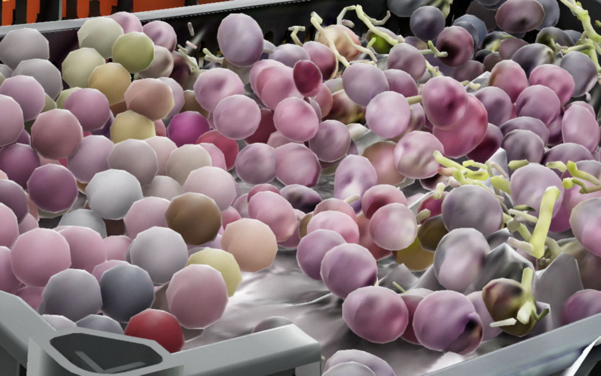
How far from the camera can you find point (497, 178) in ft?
2.226

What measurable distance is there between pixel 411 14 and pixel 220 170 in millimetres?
316

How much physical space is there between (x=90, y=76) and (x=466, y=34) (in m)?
0.266

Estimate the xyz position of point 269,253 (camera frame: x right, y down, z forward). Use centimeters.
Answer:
(-1.3, 2.6, 57.4)

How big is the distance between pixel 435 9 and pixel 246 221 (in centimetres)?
35.6

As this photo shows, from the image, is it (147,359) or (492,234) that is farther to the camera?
(492,234)

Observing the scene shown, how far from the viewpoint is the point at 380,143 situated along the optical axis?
2.363 ft

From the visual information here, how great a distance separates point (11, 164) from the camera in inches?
25.05

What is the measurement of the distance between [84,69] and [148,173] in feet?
0.357

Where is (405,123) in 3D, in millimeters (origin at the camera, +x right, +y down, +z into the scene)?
(52, -32, 708)

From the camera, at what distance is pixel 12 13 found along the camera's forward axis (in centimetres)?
77.6

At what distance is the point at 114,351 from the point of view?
1.339ft

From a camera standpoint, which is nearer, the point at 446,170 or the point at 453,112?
the point at 446,170

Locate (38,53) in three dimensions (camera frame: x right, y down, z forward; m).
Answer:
(-0.131, -0.067, 0.718)

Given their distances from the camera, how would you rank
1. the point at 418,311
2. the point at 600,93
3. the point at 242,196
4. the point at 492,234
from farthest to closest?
the point at 600,93 > the point at 242,196 > the point at 492,234 > the point at 418,311

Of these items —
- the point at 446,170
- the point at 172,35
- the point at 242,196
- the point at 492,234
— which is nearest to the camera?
the point at 492,234

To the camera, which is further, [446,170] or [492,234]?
[446,170]

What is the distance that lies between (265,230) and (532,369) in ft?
0.427

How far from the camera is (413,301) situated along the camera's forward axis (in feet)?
1.861

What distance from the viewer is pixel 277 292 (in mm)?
621

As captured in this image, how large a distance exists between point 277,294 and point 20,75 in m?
0.164

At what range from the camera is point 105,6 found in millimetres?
816

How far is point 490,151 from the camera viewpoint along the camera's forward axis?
0.744 m
